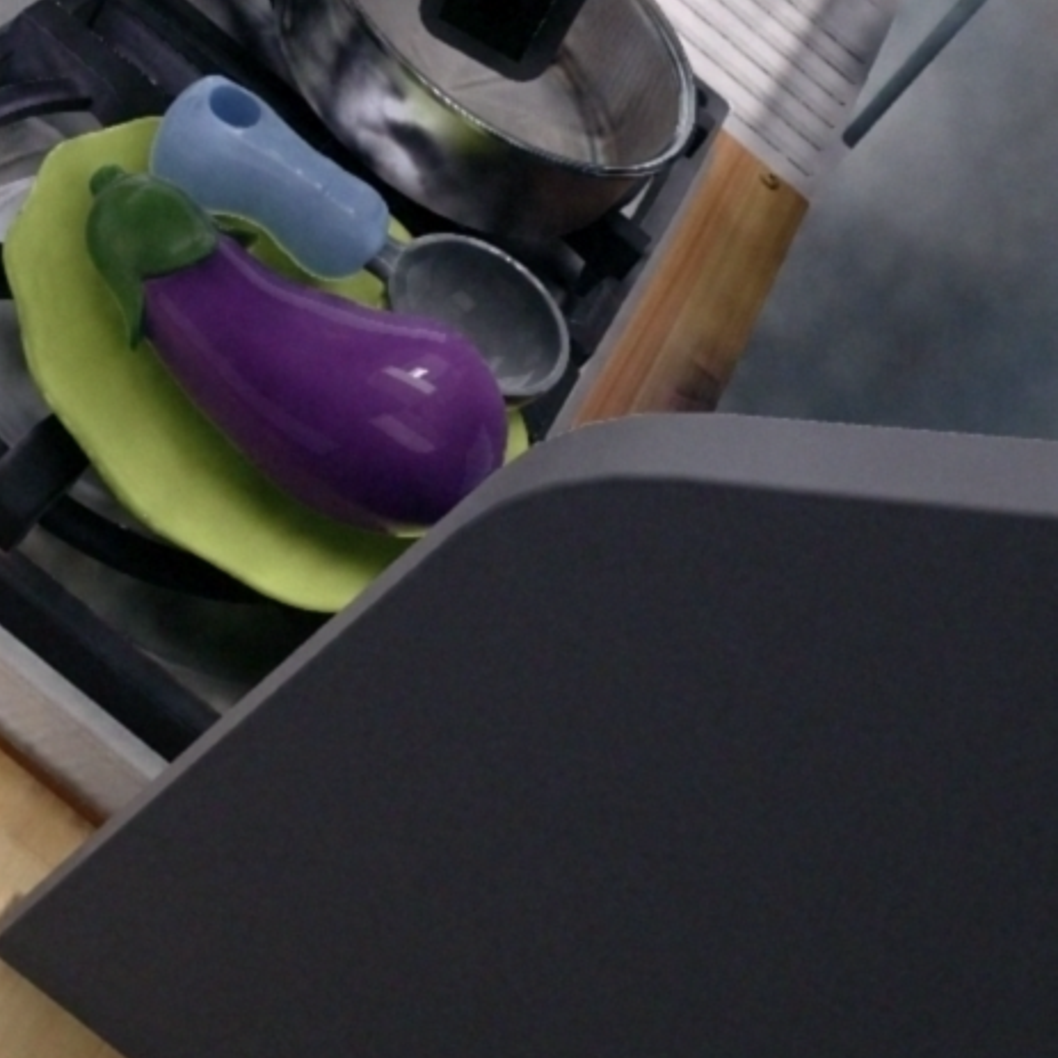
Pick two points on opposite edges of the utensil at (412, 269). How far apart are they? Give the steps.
Actual size ≈ 8.3 cm
Opposite edges: (169, 109), (563, 369)
Size in the image = sqrt((563 - 169)^2 + (369 - 109)^2) = 472 px
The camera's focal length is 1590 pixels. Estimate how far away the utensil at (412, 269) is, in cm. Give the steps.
Depth = focal length * actual size / size in the image = 1590 * 8.3 / 472 = 28.0 cm
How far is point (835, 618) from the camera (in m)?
0.134
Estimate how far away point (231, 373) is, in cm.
24.0
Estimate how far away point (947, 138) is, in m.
0.289
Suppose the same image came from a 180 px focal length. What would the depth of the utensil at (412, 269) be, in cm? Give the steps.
Depth = focal length * actual size / size in the image = 180 * 8.3 / 472 = 3.2 cm
